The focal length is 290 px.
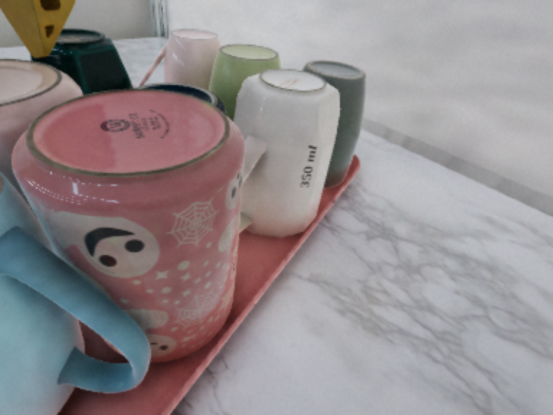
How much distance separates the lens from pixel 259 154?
18.7cm

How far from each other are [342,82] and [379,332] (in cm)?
18.9

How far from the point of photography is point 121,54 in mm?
567

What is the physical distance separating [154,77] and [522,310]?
1.849 ft

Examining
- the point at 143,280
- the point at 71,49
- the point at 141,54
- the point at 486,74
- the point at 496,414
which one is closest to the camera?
the point at 143,280

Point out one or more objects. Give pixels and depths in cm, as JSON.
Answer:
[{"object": "pink patterned mug", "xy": [124, 160], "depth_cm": 9.1}]

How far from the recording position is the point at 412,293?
0.221 metres

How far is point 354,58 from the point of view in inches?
17.31

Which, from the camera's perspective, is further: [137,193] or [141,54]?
[141,54]

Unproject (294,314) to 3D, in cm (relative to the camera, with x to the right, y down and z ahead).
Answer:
(1.1, 7.1, 19.1)

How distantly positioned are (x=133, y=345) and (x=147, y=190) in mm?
70

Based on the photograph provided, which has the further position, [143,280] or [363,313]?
[363,313]

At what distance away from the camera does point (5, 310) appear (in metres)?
0.084

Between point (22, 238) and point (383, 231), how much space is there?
25.6cm

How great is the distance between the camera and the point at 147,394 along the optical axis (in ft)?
0.458

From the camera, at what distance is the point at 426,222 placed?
11.34 inches

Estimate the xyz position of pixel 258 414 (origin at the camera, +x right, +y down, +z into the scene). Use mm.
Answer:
(-10, 106, 146)

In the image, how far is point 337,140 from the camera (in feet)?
0.868
